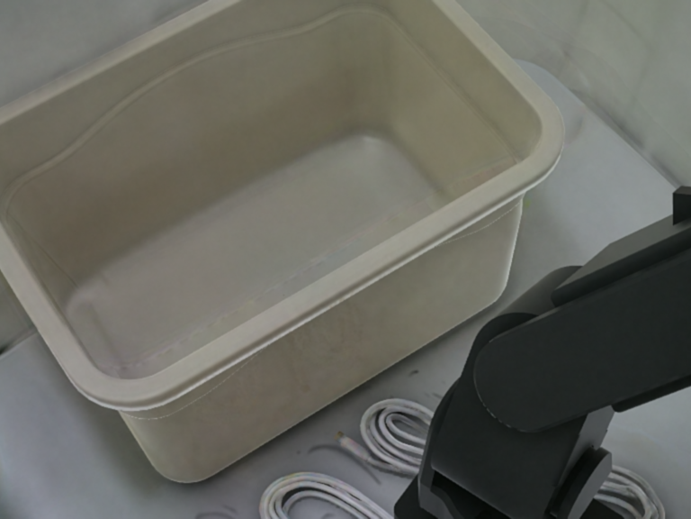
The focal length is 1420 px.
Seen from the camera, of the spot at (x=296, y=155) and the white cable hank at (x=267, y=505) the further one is the spot at (x=296, y=155).
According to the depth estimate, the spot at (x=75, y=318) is 37.4 in from the camera.
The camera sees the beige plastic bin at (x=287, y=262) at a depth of 38.0 in.
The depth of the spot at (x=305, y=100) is 38.1 in.
